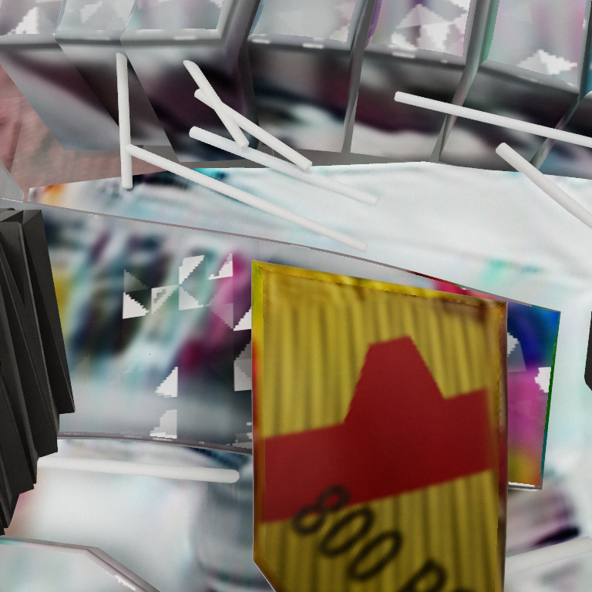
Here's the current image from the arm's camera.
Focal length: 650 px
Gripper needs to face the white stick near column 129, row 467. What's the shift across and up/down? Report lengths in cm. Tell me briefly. Move 4 centimeters to the left and 7 centimeters down.
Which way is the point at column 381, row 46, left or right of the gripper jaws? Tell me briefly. right
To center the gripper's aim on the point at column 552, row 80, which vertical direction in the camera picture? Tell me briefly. Up, toward the point at column 552, row 80.
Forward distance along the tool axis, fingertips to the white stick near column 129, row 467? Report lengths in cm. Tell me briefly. Roughly 6 centimeters.
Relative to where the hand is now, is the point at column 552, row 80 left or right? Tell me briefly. Right.
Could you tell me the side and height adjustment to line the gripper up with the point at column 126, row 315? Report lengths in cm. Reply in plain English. 5 centimeters to the left and 3 centimeters down, then it's aligned.
